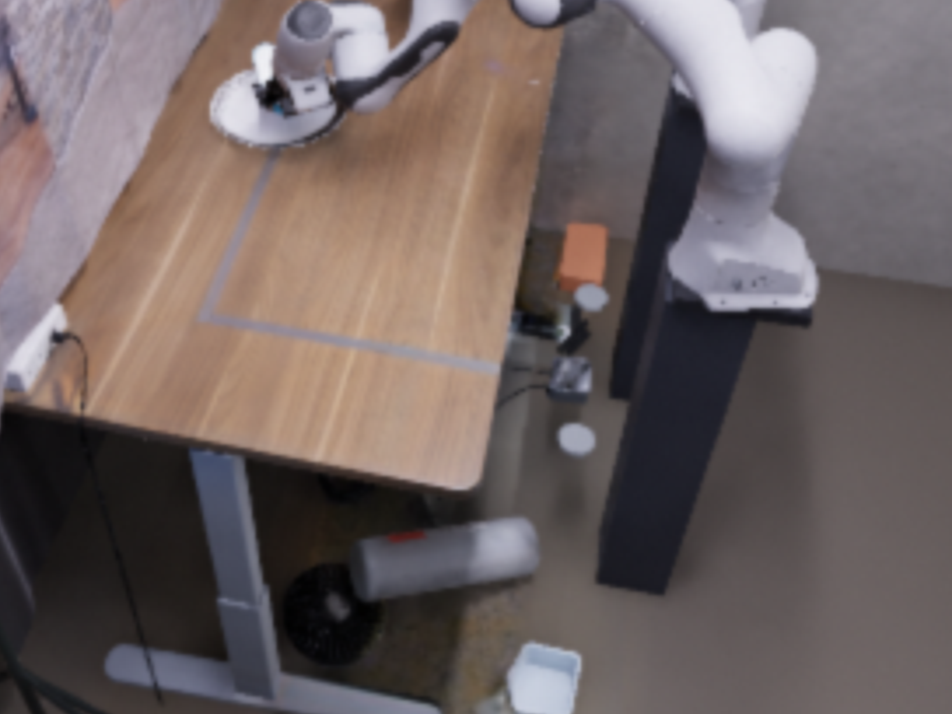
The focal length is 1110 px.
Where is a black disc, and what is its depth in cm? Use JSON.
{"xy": [320, 614], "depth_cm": 218.6}
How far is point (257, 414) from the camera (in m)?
1.579
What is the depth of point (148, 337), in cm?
168.9
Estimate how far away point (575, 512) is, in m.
2.450
